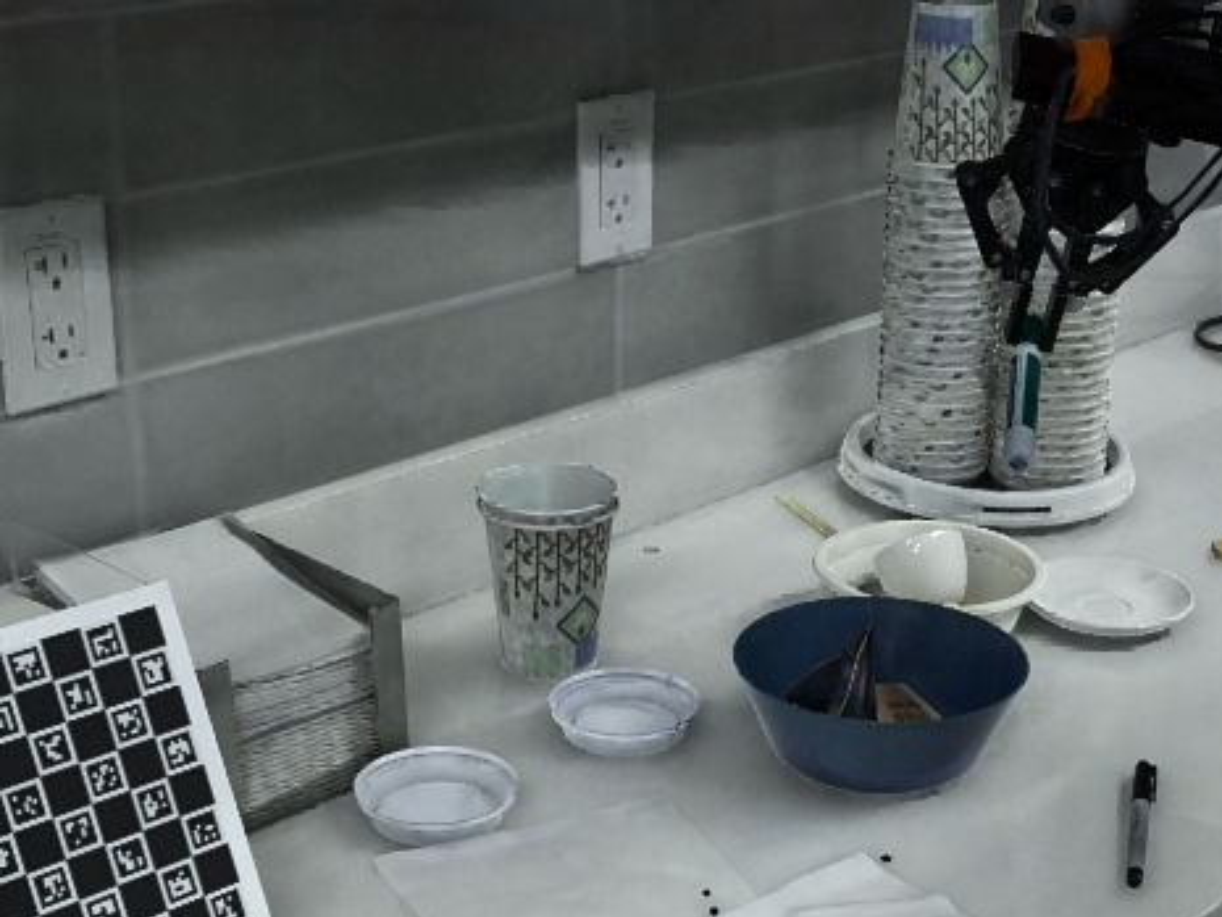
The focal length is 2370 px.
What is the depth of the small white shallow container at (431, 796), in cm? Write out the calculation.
Actual size ≈ 8.9 cm
Edge pixels: (355, 796), (514, 796)
Apparent size = 514 - 355 = 159 px
Distance from the camera = focal length × actual size / apparent size = 2370 × 8.9 / 159 = 132.7 cm
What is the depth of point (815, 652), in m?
1.482
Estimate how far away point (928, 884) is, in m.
1.303
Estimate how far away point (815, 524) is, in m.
1.771
